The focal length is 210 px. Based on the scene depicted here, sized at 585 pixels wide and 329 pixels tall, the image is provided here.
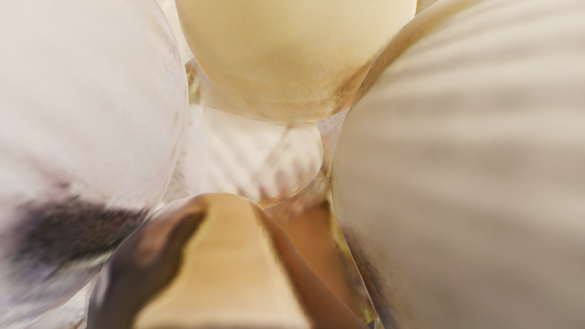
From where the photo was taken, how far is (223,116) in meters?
0.072

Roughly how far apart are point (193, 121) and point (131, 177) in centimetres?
3.1

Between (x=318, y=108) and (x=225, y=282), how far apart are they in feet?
0.183

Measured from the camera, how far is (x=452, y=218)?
0.089ft

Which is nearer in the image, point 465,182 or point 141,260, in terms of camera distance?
point 465,182

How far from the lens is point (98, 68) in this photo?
37 mm

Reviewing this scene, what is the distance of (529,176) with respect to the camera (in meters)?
0.023

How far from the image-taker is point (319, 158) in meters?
0.092

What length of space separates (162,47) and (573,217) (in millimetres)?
72

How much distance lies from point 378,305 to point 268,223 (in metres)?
0.034

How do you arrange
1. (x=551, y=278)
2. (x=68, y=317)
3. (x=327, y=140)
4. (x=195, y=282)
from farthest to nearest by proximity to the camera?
(x=327, y=140), (x=68, y=317), (x=195, y=282), (x=551, y=278)

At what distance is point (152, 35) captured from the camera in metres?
0.047

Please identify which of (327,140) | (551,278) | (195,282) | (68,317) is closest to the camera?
(551,278)

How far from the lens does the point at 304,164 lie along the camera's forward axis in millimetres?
85

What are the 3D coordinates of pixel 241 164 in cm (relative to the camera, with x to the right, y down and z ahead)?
(-1.8, 0.0, 7.5)

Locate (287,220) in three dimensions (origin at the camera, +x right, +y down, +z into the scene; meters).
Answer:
(-0.002, 0.027, 0.103)

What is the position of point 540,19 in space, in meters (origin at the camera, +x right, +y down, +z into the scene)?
(0.035, -0.020, 0.030)

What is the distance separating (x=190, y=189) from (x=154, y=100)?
0.144 ft

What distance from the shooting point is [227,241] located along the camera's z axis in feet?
0.166

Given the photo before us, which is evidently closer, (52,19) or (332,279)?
(52,19)

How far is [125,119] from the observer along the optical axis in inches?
1.69

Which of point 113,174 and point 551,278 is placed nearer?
point 551,278
